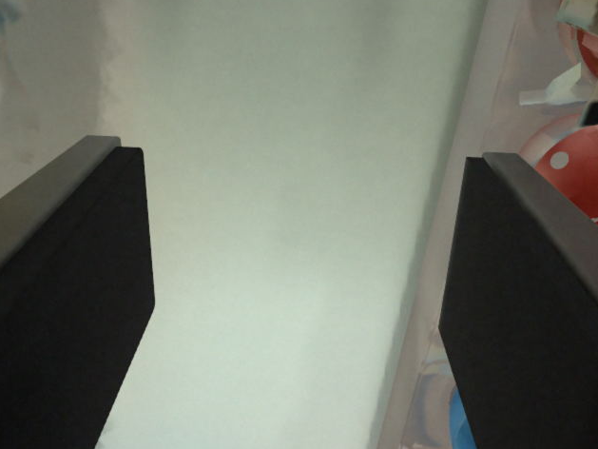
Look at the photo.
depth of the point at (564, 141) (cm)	13
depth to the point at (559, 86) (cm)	10
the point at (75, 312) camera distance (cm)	5
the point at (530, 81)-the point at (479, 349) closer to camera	point at (479, 349)
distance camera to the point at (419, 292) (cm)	16
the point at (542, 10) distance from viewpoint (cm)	11
